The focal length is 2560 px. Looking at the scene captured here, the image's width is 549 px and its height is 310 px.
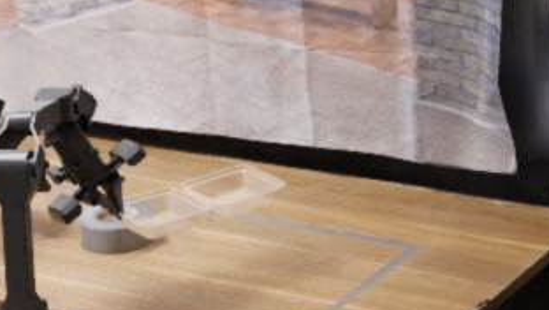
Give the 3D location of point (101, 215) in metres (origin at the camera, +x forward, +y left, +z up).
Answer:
(4.717, 0.319, -0.112)

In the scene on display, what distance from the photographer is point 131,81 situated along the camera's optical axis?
5.06m

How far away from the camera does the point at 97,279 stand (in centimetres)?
454.7

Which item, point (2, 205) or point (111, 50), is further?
point (111, 50)

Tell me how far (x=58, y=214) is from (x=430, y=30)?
800 millimetres

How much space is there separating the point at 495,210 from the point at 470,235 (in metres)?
0.12

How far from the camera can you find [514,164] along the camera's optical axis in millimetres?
4633

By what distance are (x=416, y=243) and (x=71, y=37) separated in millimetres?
934

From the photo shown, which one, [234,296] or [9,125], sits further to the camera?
[234,296]

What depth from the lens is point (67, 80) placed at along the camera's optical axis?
16.914ft

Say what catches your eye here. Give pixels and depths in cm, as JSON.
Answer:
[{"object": "clear clamshell container", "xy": [139, 212], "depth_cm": 445.3}]

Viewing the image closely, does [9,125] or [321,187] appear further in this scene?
[321,187]

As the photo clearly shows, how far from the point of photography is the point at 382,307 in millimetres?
4340

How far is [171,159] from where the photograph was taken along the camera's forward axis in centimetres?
505.9

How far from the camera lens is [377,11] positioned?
4.70 m

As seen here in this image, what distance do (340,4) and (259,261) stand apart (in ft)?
1.71

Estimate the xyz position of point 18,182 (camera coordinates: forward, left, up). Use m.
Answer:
(4.025, 0.402, -0.043)

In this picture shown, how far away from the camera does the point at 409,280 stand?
14.538 ft
